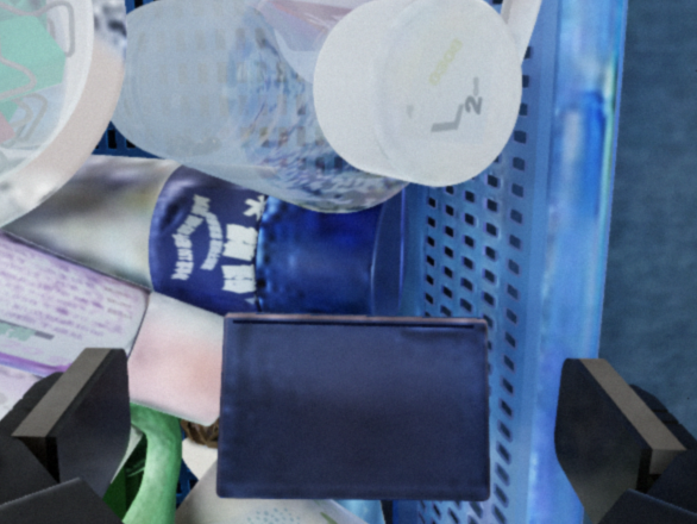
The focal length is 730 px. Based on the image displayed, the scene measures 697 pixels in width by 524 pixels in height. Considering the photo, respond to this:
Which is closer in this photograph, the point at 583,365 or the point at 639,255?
the point at 583,365

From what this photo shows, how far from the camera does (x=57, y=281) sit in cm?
19.4

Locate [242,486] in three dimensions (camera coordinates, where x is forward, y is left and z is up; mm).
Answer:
(142, 21, -44)

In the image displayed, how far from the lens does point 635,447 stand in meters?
0.110

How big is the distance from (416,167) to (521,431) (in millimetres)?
121

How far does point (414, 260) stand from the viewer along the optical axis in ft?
0.970

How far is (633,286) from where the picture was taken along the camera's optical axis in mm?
308

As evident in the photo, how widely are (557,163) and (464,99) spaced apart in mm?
71

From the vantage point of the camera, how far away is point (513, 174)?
0.214m

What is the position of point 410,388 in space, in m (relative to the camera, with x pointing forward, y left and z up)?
(0.146, -0.012, -0.025)

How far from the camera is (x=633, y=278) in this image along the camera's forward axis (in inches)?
12.10

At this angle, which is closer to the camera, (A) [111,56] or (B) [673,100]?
(A) [111,56]

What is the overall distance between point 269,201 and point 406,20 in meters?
0.095

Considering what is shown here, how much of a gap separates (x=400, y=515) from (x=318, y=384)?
0.678ft

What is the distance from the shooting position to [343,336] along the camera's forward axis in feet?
0.484

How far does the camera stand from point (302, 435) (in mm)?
144

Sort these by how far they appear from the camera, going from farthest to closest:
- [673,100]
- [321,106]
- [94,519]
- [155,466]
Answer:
[673,100] > [155,466] > [321,106] > [94,519]
